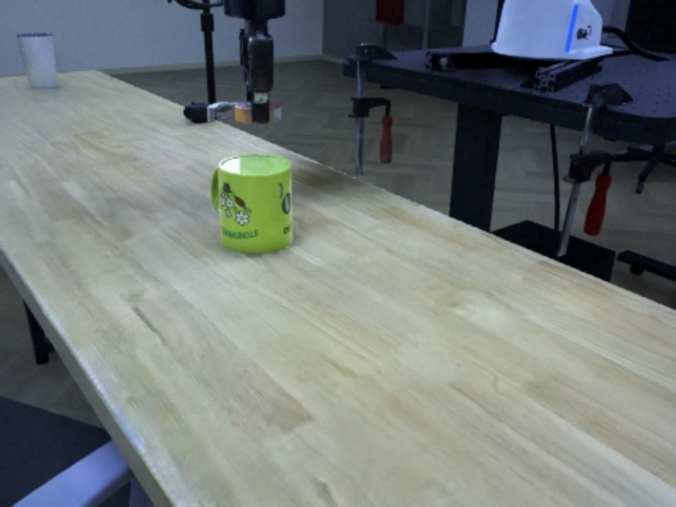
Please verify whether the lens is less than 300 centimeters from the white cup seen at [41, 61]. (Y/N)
Y
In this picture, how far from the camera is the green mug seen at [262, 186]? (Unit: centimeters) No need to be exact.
70 centimeters
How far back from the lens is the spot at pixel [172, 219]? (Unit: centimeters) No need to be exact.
83 centimeters
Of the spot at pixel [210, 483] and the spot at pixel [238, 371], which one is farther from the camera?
the spot at pixel [238, 371]
